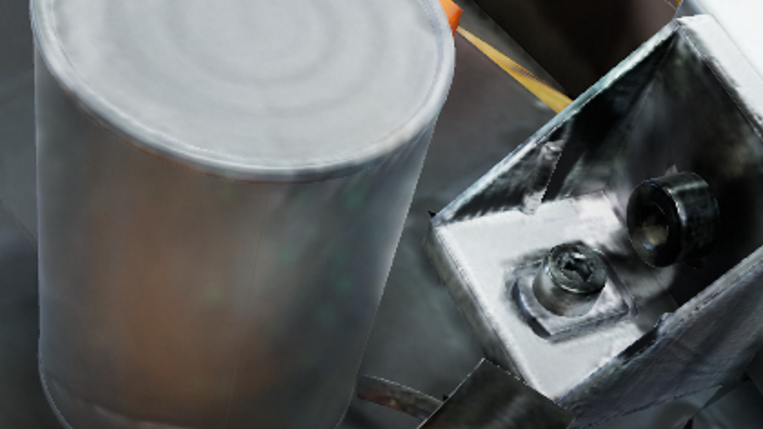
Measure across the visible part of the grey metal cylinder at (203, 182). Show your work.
Actual size ≈ 4.1 cm
Edge pixels: (36, 182), (417, 182)
Size in pixels = 417 - 36 = 381 px
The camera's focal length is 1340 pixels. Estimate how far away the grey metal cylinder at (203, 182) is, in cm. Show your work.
Depth = focal length * actual size / size in pixels = 1340 * 4.1 / 381 = 14.4 cm
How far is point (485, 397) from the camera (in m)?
0.163
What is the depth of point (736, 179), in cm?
19.1
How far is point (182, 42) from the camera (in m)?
0.135
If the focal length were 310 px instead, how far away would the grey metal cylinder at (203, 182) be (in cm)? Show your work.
Depth = focal length * actual size / size in pixels = 310 * 4.1 / 381 = 3.3 cm
